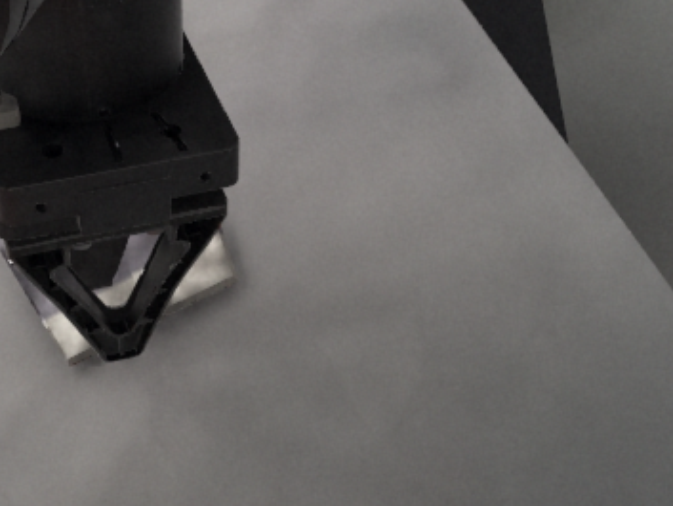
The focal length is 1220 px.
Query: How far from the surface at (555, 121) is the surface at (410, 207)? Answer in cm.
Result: approximately 62.3 centimetres
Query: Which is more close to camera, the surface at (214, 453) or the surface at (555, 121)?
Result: the surface at (214, 453)
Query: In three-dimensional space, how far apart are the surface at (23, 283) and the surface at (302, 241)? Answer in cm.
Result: approximately 10.5 centimetres
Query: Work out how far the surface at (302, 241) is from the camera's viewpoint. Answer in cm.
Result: approximately 42.6 centimetres
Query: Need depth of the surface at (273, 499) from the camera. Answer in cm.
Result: approximately 36.3 centimetres
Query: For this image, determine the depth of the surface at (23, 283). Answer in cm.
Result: approximately 44.1 centimetres
